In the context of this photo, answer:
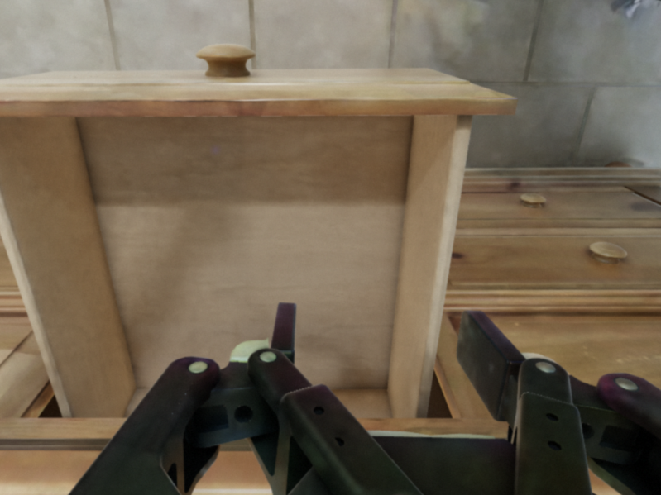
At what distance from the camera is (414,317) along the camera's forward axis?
412mm

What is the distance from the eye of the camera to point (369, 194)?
44.2 cm

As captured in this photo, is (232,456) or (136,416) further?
(232,456)

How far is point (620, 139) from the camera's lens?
1065mm

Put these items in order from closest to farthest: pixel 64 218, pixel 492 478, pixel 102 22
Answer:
pixel 492 478 < pixel 64 218 < pixel 102 22

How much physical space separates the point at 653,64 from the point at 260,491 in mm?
1199

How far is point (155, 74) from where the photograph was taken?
0.332 meters

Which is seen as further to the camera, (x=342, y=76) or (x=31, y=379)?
(x=31, y=379)

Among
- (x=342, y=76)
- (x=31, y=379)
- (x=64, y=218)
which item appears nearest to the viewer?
(x=342, y=76)

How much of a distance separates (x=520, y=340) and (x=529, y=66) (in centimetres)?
75.6

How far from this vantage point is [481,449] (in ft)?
0.311

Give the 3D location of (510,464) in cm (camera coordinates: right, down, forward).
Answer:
(3.7, 4.4, 9.1)

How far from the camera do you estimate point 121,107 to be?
259 millimetres

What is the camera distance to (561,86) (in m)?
1.004

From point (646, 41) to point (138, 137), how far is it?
1105 mm

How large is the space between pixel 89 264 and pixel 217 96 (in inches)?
10.35

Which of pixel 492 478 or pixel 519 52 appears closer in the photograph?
pixel 492 478

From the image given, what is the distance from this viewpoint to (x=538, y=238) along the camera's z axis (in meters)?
0.709

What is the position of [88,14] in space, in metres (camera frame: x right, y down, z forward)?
(-0.526, -0.506, 0.881)

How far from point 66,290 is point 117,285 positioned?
0.094m

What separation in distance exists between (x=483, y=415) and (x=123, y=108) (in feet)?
1.234

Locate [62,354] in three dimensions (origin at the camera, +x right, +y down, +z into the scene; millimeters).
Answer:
(-245, 97, 379)

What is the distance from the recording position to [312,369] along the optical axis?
0.545m
